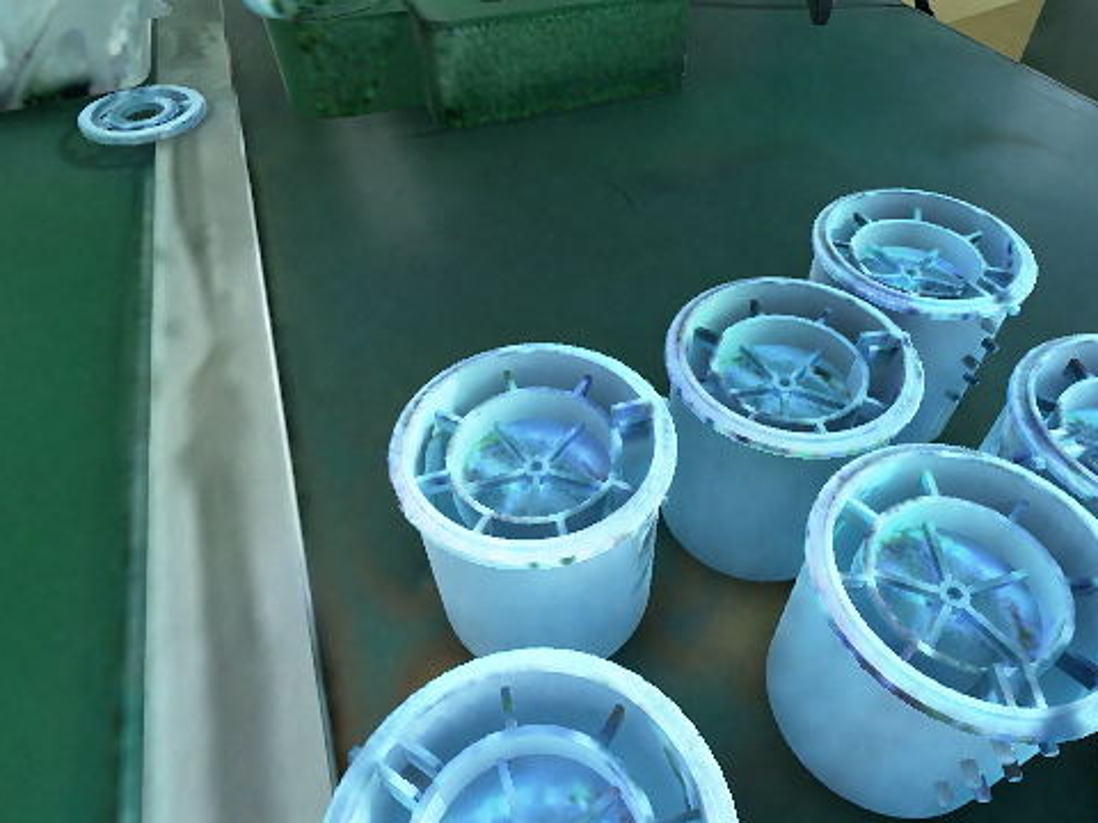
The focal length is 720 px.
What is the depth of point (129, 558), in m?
0.18
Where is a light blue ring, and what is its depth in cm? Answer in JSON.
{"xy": [97, 126], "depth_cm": 31.5}
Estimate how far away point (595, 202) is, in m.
0.30
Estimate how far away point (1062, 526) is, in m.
0.13
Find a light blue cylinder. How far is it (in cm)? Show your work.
Position in the image: (1044, 616)
Edges: (776, 722), (1096, 519)
Size in the image = √((1096 − 776)² + (722 − 519)²) = 379 px
Physical size ≈ 7.2 cm
Distance = focal length × physical size / size in the image = 720 × 7.2 / 379 = 13.7 cm
